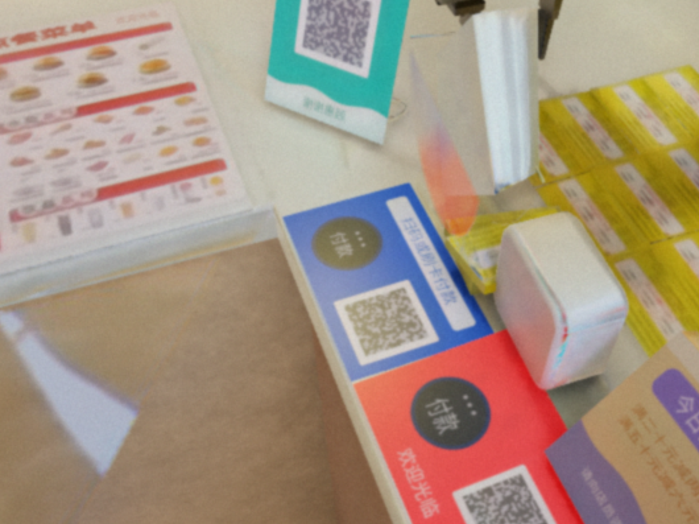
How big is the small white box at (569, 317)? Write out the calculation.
Physical size ≈ 11.3 cm
Opposite edges: (521, 221), (598, 374)
Size in pixels = √((598 - 521)² + (374 - 221)²) = 171 px
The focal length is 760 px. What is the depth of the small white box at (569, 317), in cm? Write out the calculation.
Distance from the camera = focal length × physical size / size in pixels = 760 × 11.3 / 171 = 50.2 cm
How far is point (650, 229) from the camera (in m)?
0.602
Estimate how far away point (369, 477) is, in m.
0.716
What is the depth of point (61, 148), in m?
0.630
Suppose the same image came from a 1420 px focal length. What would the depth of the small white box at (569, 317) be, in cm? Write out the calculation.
Distance from the camera = focal length × physical size / size in pixels = 1420 × 11.3 / 171 = 93.8 cm
